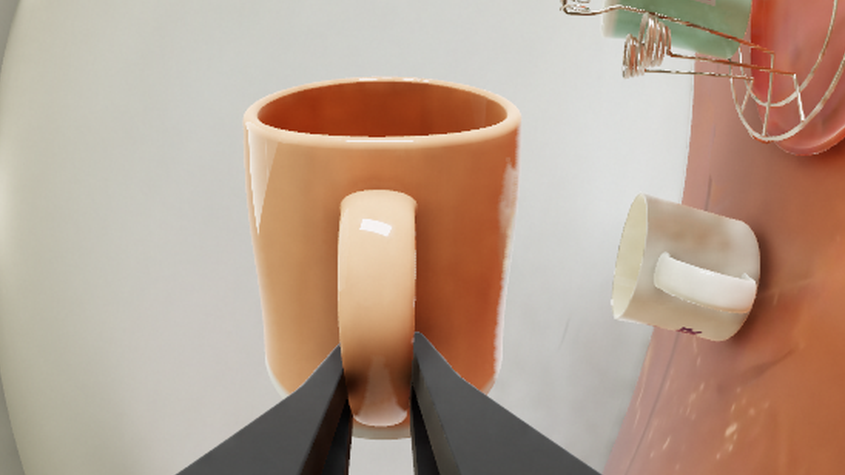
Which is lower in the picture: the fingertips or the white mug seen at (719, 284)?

The fingertips

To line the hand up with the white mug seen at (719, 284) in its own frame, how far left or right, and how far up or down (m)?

right 0.175; down 0.014

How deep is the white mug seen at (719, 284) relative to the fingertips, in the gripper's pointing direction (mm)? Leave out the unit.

61

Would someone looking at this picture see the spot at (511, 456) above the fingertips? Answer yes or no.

No

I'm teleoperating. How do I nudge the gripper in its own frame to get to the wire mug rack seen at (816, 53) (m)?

right 0.245; up 0.123; forward 0.088

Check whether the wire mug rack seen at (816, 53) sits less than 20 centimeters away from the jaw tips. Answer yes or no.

No

